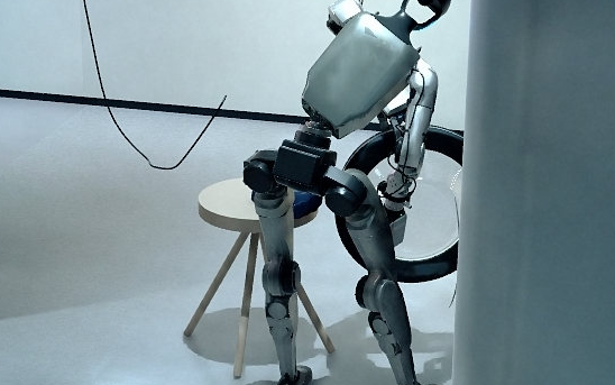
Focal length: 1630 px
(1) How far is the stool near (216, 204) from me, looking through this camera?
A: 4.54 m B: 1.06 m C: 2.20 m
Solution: A
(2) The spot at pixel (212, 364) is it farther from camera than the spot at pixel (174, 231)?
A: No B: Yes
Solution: A
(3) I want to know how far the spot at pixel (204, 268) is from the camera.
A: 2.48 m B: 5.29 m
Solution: B
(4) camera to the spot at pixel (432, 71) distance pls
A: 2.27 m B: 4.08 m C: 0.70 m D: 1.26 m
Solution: B
